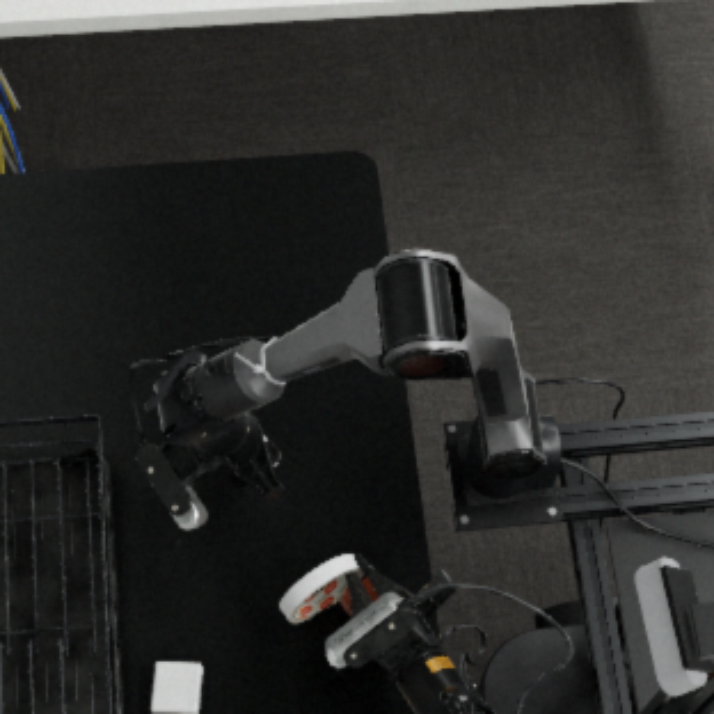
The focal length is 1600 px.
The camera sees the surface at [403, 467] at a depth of 174 centimetres.
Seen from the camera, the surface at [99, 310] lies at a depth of 181 centimetres.
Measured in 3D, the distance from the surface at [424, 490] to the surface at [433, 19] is 90 centimetres.
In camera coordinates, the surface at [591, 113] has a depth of 281 centimetres.
